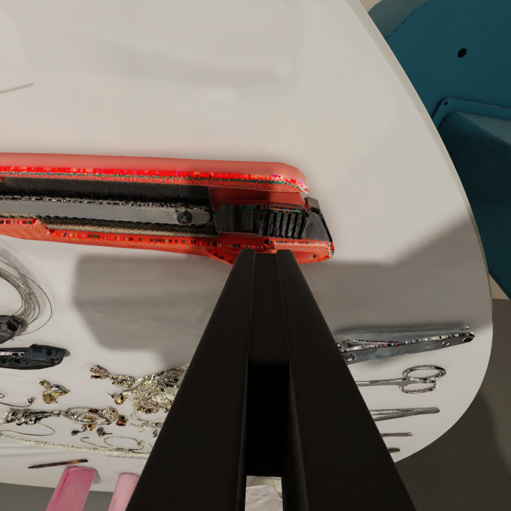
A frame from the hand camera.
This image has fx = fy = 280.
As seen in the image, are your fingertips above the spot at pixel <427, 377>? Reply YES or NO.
YES
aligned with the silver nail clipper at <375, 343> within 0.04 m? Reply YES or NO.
NO
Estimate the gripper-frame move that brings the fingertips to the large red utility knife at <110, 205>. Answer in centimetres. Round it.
left by 5 cm, up by 2 cm and forward by 3 cm
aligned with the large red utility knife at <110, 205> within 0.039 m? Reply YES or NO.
NO
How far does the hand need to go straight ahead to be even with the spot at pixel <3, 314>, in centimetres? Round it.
7 cm
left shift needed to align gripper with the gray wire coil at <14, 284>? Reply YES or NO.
YES
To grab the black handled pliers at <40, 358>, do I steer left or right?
left
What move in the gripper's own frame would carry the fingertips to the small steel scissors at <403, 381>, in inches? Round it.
right by 4 in, down by 5 in and forward by 4 in
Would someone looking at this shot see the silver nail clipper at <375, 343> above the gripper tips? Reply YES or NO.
NO
